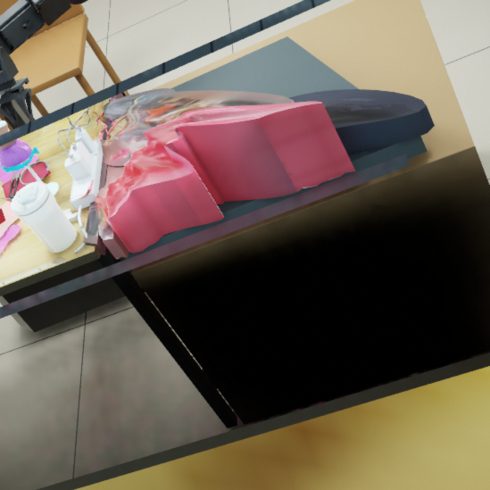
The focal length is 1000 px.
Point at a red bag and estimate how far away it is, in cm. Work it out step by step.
Pixel: (241, 162)
Edge pixels: (196, 109), (230, 200)
Apparent size = sqrt((230 - 196)^2 + (200 - 109)^2) = 97 px
Real size ≈ 21.4 cm
Depth = focal length * real size / apparent size = 1000 * 21.4 / 97 = 220.6 cm
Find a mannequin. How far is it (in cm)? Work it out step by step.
Pixel: (19, 147)
Edge pixels: (19, 170), (26, 142)
Apparent size = sqrt((26 - 19)^2 + (170 - 142)^2) = 29 px
Real size ≈ 6.9 cm
Depth = focal length * real size / apparent size = 1000 * 6.9 / 29 = 237.9 cm
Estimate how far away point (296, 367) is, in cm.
251.1
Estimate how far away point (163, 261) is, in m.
2.267
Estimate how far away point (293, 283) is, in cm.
230.8
